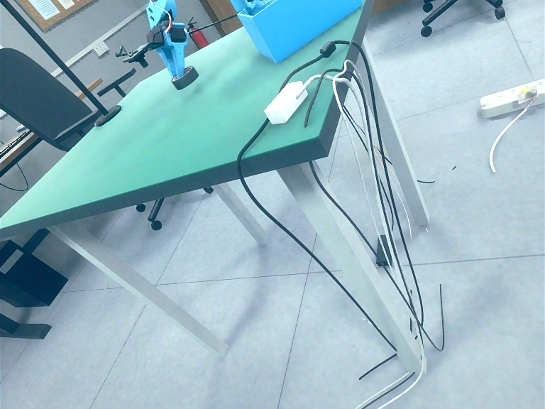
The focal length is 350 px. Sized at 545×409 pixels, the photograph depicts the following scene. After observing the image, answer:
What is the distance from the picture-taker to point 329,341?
1.020 meters

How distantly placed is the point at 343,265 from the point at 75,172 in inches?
22.70

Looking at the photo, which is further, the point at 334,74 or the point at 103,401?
the point at 103,401

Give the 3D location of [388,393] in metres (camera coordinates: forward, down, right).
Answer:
(0.850, 0.456, 0.280)

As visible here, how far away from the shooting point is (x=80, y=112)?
2.012m

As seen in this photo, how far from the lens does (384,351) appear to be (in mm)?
924

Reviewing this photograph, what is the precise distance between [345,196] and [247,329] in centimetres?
63.7

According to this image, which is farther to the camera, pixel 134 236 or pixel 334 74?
pixel 134 236

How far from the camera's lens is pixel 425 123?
58.83 inches

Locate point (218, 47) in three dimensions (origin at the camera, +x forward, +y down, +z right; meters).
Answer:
(0.907, -0.405, -0.140)

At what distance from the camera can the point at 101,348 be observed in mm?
1532

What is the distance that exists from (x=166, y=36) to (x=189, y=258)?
119.3 cm

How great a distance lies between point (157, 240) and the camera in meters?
1.949

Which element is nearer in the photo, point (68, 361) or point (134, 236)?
point (68, 361)

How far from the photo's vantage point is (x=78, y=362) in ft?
5.061

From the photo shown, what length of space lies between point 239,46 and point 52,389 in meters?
1.601

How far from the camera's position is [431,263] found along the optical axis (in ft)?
3.379
